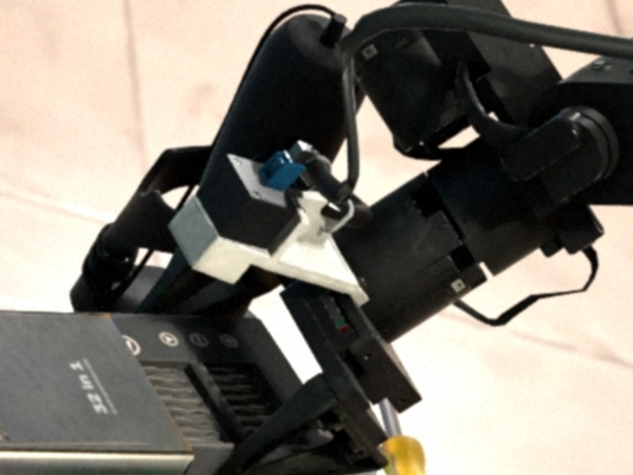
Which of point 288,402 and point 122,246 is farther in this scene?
point 122,246

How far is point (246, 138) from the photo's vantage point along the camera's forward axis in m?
2.356

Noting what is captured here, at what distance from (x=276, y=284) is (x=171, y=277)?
2.34 inches

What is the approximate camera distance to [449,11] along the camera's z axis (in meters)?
2.147

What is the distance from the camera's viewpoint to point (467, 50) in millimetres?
2209

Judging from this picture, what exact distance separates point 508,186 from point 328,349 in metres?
0.109

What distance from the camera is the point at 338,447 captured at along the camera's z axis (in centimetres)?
223.6

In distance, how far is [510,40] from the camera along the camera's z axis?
2.224 meters

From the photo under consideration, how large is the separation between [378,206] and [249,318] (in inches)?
4.15

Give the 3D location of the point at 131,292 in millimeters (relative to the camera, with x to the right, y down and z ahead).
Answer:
(-91, 27, 2449)

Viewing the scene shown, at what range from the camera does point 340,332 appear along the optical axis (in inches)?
86.82

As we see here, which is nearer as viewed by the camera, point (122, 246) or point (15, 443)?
point (15, 443)

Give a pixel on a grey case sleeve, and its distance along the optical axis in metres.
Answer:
(14,349), 2.205 metres

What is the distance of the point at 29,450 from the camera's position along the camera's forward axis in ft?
7.058

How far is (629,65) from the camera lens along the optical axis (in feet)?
7.142

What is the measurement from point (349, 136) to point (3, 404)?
7.48 inches

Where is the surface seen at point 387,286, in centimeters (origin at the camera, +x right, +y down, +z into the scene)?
(3.2, 2.2, 222.2)
